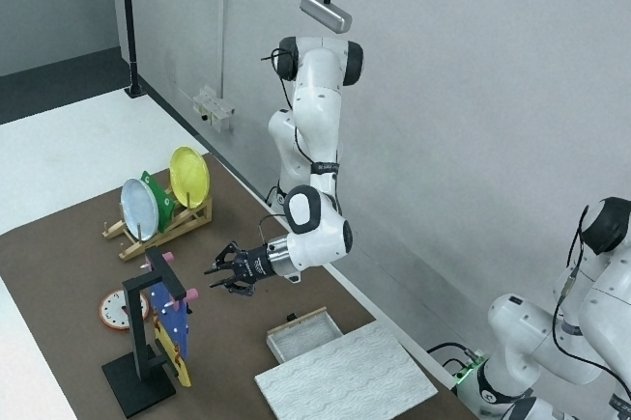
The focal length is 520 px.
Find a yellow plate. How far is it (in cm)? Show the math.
Location: (190, 172)
Edges: (186, 145), (193, 208)
Apparent span = sqrt((193 - 186)^2 + (208 - 145)^2) = 63 px
Real span ≈ 18.6 cm
Depth = focal length * real span / apparent span = 520 * 18.6 / 63 = 153.5 cm
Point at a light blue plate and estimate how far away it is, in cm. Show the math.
Location: (137, 191)
Edges: (134, 177), (146, 240)
Apparent span = sqrt((146 - 134)^2 + (240 - 177)^2) = 64 px
Real span ≈ 18.3 cm
Depth = focal length * real span / apparent span = 520 * 18.3 / 64 = 148.7 cm
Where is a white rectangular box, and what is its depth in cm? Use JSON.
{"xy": [322, 404], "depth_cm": 119.2}
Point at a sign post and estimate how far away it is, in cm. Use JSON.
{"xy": [136, 368], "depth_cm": 123.9}
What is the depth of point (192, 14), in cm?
263.5
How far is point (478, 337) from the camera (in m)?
1.967
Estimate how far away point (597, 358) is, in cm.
110.5
